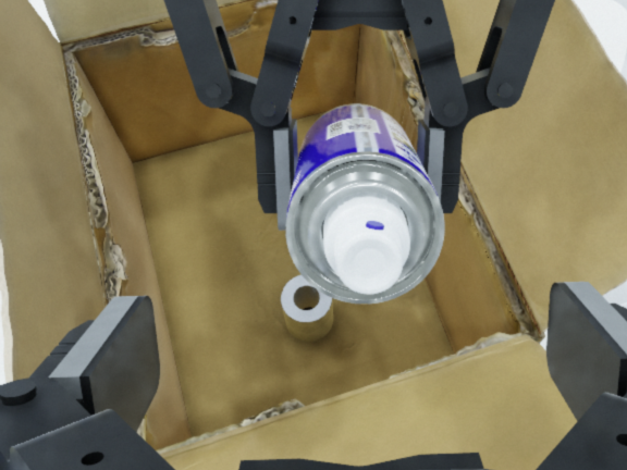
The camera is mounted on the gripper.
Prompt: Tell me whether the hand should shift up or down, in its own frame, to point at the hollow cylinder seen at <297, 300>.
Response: Down.

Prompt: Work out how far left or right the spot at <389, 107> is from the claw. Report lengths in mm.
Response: Right by 37 millimetres.

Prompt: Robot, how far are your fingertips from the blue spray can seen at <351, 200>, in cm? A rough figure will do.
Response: Approx. 4 centimetres.

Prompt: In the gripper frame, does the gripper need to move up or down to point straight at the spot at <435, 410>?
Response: Down.

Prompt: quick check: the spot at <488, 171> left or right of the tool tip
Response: Right.

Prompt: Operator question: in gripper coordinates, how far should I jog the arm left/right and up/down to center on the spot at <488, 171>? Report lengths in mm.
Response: Right by 88 millimetres and down by 23 millimetres.

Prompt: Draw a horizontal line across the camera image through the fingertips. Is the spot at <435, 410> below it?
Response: Yep.

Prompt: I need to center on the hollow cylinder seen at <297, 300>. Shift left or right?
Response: Left.

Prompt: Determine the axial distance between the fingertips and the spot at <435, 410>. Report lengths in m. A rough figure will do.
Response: Approx. 0.16 metres.

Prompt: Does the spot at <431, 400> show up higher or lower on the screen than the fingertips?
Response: Lower.

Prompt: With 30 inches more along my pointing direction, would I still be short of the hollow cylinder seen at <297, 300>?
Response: Nope.

